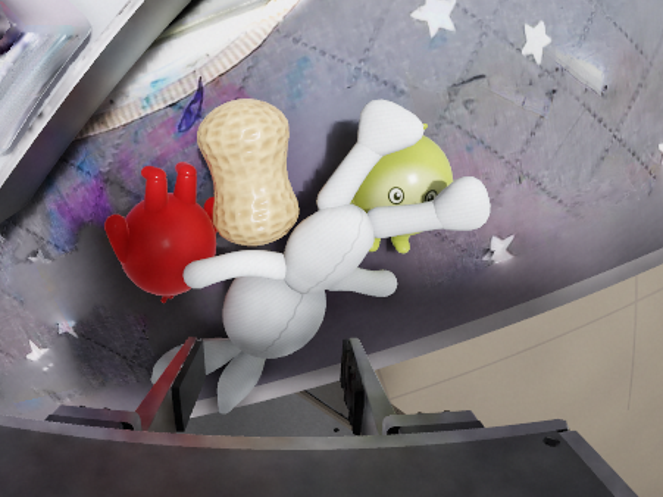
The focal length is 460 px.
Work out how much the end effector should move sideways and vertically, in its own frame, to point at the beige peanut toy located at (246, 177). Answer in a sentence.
The in-plane displacement from the gripper axis to the beige peanut toy located at (246, 177) amounts to 1.2 centimeters to the left and 7.9 centimeters up.
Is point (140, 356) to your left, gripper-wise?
yes
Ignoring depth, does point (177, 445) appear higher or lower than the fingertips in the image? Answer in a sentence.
Point (177, 445) is lower in the image.
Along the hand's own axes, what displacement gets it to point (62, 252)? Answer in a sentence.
Expressed in the hand's own frame, the displacement to point (62, 252) is 13.2 centimeters to the left, 3.7 centimeters up and 6.5 centimeters forward.
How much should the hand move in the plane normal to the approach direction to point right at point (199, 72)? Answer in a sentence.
In the plane perpendicular to the gripper's axis, the tool must move to align with point (199, 72) by 3.9 centimeters to the left and 13.3 centimeters up.
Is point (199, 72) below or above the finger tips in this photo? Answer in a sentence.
In the photo, point (199, 72) is above the finger tips.
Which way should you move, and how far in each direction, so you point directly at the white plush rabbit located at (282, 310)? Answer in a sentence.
You point straight at the white plush rabbit after moving 0.4 centimeters to the right and 1.8 centimeters up.
